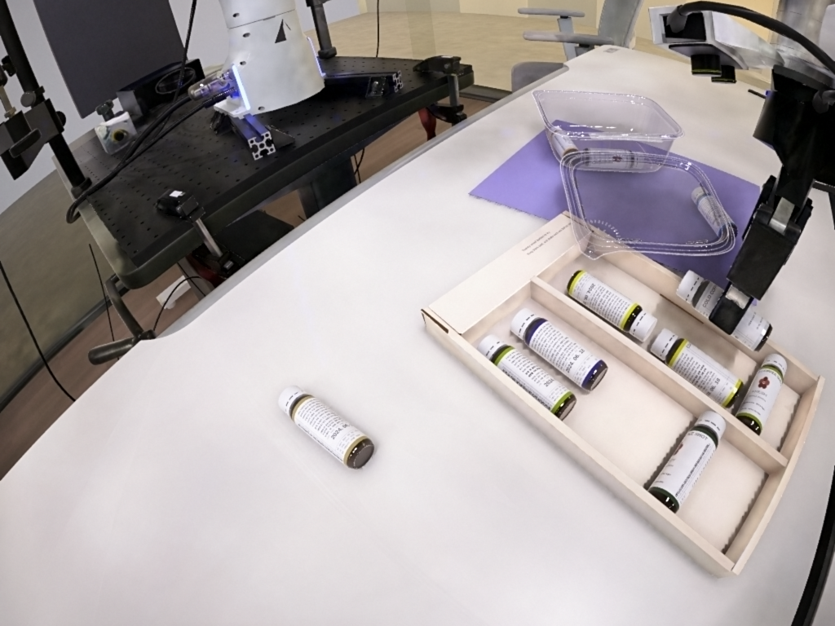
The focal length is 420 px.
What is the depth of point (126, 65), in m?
1.202
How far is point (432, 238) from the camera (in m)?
0.420
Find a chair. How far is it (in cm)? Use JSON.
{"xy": [620, 11], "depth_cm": 131.7}
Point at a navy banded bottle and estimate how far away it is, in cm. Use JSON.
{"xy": [589, 376], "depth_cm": 26.6}
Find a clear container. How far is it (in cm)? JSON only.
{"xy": [656, 205], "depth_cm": 35.4}
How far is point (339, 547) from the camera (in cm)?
23.3
